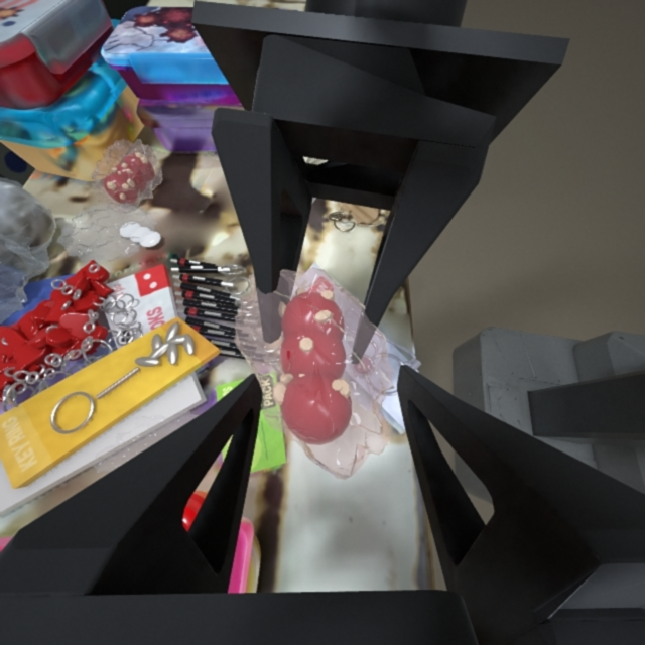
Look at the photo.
Question: how far from the white card at pixel 189,388 are the gripper tips right now
Give it in inches. Round it.
Answer: 6

Question: In which direction and by how much should the end effector translate sideways to align with the yellow keychain card at pixel 84,401, in inches? Round it. Positive means left.
Answer: 8

Question: For alignment with the clear bag at pixel 115,233, would you move the gripper left or right?
Answer: left

Question: To center point 499,96 on the gripper's axis, what sideways and vertical motion is required, in inches? Round it. Count left and up as positive.
Answer: (-2, 4)

Question: point 116,320 or point 361,189 closer to fingers
Answer: point 361,189

